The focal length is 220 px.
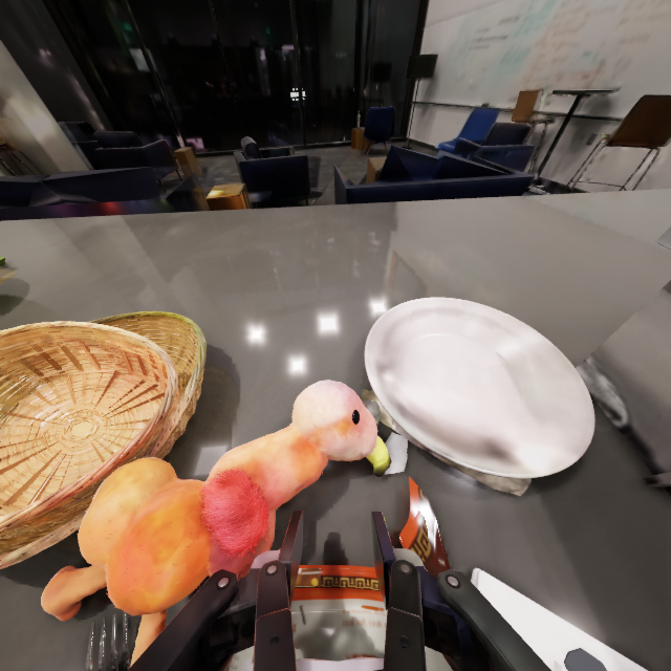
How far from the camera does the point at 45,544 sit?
0.131 m

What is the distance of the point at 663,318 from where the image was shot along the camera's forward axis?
18.5 centimetres

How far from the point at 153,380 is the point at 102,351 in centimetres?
6.5

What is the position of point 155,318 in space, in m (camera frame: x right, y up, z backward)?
(-0.216, 0.021, -0.270)

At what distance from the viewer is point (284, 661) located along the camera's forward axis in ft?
0.215

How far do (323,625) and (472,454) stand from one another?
0.145m

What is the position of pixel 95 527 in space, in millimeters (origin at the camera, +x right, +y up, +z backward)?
(-120, -97, -113)

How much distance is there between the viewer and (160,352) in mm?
204

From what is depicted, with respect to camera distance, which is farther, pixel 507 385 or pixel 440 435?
pixel 507 385

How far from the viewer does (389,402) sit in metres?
0.210

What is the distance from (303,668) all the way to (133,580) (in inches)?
3.56

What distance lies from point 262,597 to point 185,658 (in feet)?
0.082

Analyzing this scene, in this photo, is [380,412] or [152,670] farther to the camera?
[380,412]

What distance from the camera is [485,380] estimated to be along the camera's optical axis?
0.822 feet

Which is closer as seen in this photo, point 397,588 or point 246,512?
point 397,588

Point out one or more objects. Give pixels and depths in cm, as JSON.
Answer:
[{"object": "white plate", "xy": [460, 363], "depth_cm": 26.6}, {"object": "orange plush toy", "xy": [168, 518], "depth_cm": 11.7}]

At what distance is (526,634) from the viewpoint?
0.129 m

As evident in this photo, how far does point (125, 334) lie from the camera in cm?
21.9
